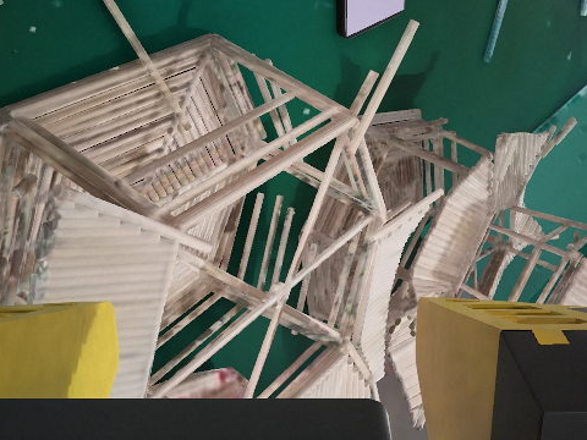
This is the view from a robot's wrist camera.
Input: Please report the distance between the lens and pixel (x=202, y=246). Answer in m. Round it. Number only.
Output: 0.33
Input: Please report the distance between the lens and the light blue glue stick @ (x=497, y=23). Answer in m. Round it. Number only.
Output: 0.72
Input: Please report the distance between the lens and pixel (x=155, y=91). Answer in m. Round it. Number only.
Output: 0.43
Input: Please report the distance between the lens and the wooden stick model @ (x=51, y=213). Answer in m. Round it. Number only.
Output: 0.28
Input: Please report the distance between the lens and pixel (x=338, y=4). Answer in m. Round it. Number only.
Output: 0.53
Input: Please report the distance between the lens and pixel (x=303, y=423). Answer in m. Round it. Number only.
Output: 0.07
